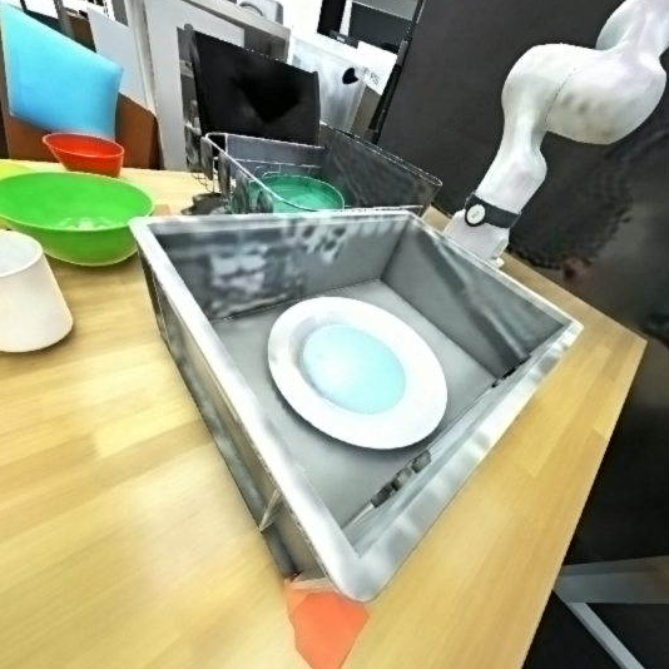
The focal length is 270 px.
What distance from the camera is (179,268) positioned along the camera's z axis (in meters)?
0.254

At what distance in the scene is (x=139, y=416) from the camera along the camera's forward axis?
22.7cm

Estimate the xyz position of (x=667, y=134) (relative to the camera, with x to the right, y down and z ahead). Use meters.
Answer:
(0.754, -0.451, 0.673)

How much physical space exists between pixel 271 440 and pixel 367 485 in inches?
6.45

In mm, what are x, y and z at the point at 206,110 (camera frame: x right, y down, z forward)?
(-421, -711, 870)

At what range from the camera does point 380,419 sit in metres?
0.294

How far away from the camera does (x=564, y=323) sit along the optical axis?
0.339 m

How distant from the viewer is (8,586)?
5.50 inches

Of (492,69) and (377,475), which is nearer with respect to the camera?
(377,475)

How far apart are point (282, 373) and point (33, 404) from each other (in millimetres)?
211

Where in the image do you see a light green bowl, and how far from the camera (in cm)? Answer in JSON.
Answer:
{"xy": [72, 192], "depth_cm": 35.5}

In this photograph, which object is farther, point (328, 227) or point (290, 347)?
point (328, 227)

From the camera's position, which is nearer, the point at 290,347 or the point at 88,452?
the point at 88,452

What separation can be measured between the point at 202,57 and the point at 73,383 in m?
1.069

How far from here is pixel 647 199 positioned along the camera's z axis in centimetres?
71.4

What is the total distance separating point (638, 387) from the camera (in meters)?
0.797

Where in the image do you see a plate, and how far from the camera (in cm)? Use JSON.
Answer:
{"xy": [351, 390], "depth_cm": 31.3}

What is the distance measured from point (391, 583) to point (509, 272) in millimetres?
821

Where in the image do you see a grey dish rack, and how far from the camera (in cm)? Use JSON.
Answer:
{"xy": [267, 157], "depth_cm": 57.5}

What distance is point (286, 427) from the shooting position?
10.21 inches
